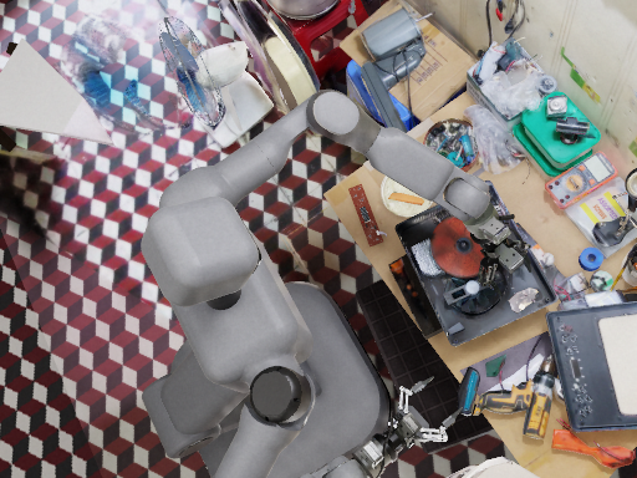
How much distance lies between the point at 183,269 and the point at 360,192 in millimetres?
1027

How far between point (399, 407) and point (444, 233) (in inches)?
18.94

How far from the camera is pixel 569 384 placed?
1.766 metres

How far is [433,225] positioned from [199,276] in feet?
3.128

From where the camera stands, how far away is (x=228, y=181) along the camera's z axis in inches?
59.18

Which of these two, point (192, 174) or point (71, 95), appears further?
point (71, 95)

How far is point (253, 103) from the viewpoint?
2741 mm

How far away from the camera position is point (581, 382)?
5.774ft

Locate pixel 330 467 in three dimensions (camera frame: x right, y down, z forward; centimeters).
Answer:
(2.5, 47.6, 156.9)

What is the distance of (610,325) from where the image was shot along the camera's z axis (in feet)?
5.796

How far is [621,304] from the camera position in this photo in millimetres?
1761

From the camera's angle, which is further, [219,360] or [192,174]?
[192,174]

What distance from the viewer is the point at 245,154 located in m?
1.514

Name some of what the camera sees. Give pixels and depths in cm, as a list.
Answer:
- white table [21, 105]: 272.5 cm
- orange digital multimeter [576, 186]: 189.0 cm
- desk fan [209, 82]: 249.4 cm

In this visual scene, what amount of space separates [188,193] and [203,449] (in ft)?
3.626

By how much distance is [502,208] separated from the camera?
1.901 meters

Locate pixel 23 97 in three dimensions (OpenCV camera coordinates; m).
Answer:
(-1.073, -0.513, 2.734)

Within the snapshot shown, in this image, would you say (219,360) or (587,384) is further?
(587,384)
